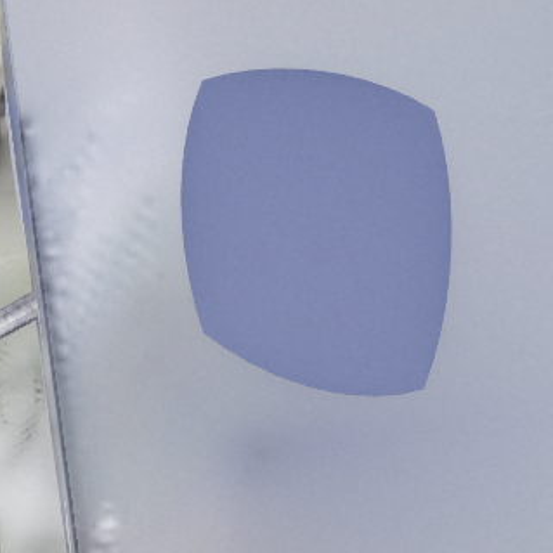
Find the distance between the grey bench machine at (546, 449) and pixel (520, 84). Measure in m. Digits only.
0.121
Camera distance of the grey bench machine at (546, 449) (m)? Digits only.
0.962
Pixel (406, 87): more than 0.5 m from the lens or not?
Yes
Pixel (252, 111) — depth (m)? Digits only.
1.001
